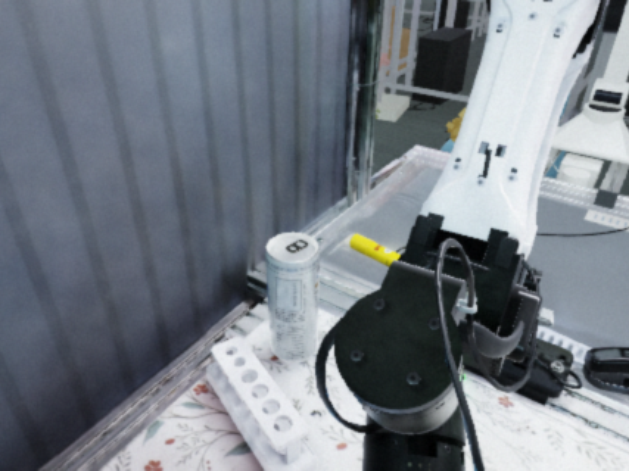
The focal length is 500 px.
viewer distance to the drink can seen at (x=296, y=309): 52.7 centimeters
viewer distance to the yellow glue stick seen at (x=373, y=249): 73.6 centimeters
viewer distance to the white plastic test tube rack seen at (x=257, y=393): 52.2 centimeters
viewer distance to pixel (x=24, y=462): 49.5 centimeters
viewer distance to pixel (x=613, y=448): 49.9 centimeters
viewer distance to pixel (x=246, y=420): 49.6 centimeters
pixel (x=176, y=249) z-depth: 57.4 centimeters
